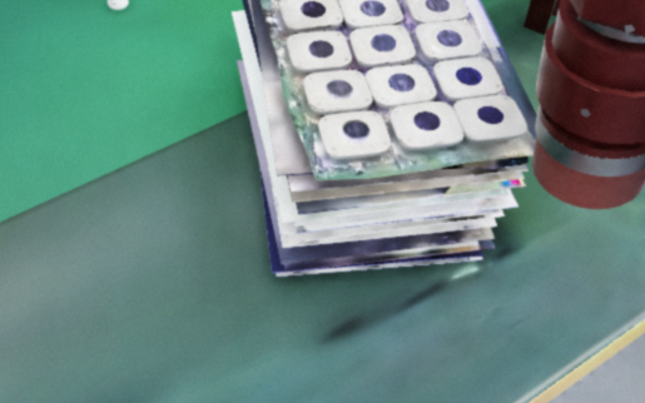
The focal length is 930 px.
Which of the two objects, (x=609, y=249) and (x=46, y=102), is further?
(x=46, y=102)

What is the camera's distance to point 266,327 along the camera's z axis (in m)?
0.690

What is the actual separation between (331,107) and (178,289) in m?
0.191

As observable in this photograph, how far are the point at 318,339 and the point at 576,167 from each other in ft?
0.856

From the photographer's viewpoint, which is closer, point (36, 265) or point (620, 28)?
point (620, 28)

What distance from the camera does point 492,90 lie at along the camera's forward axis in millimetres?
647

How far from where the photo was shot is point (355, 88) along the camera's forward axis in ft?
2.098

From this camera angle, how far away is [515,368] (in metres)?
0.682

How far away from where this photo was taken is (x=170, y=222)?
74.6 centimetres

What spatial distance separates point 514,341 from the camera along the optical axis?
697mm

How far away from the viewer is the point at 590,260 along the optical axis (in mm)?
750

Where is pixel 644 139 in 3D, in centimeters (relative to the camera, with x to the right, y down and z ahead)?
(16.5, -3.2, 47.6)

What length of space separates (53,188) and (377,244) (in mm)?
272

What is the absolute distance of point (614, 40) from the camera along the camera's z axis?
1.479 ft

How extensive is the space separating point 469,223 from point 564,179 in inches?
7.71

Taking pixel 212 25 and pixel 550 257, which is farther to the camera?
pixel 212 25

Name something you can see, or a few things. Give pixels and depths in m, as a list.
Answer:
- rectangular sheet (391, 81): 0.646 m

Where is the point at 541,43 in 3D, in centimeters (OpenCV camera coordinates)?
(21.5, -15.6, 91.6)
